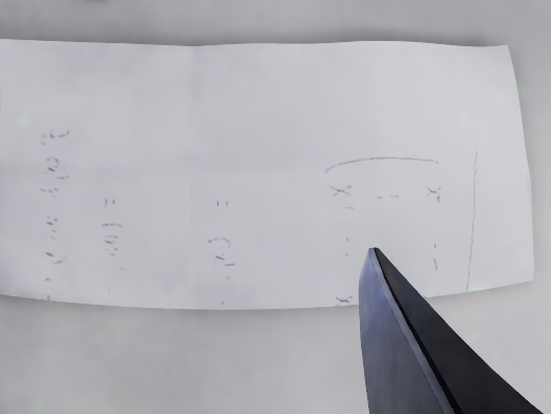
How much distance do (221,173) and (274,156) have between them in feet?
0.07

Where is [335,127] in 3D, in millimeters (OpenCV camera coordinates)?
(24, -31, 186)

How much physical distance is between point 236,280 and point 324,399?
2.37 inches

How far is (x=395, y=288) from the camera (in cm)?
9.4

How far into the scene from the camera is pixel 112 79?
17.4 cm

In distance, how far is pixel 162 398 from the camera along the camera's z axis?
0.17 meters

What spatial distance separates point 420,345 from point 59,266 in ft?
0.45

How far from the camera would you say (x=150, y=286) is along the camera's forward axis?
17.6 centimetres

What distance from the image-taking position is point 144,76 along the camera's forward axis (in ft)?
0.58

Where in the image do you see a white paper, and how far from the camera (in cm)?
(270, 181), 18.4 cm

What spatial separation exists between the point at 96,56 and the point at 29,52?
0.03 meters

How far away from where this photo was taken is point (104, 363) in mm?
171

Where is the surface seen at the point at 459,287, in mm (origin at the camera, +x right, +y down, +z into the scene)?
(77, 36, 190)

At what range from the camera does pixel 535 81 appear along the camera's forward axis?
21.5cm

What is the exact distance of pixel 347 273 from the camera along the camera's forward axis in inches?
7.20
